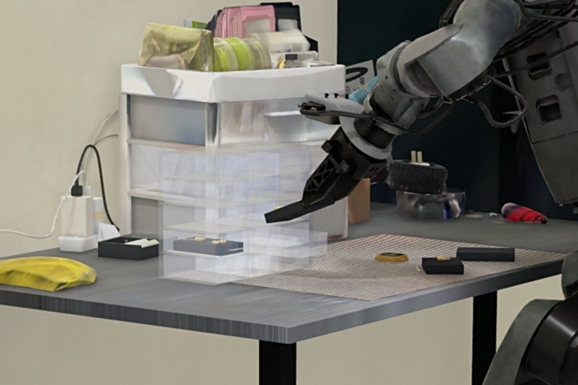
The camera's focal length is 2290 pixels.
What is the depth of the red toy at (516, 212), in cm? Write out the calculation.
Real size ≈ 6.2 cm
Edges: (501, 211), (542, 215)
Apparent size = sqrt((542 - 501)^2 + (215 - 211)^2) = 41 px
Distance from the camera = focal length * real size / apparent size = 2290 * 6.2 / 41 = 346.3 cm
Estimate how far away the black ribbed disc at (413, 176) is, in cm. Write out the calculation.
Real size ≈ 8.2 cm
Edges: (389, 173), (445, 181)
Apparent size = sqrt((445 - 389)^2 + (181 - 173)^2) = 57 px
Distance from the camera = focal length * real size / apparent size = 2290 * 8.2 / 57 = 329.4 cm
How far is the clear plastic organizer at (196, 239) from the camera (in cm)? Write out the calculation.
Real size ≈ 17.4 cm
Edges: (230, 143), (245, 279)
Apparent size = sqrt((245 - 230)^2 + (279 - 143)^2) = 137 px
Distance from the camera = focal length * real size / apparent size = 2290 * 17.4 / 137 = 290.8 cm
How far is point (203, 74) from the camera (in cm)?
294.2
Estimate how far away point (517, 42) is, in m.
2.546
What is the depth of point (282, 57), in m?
3.065
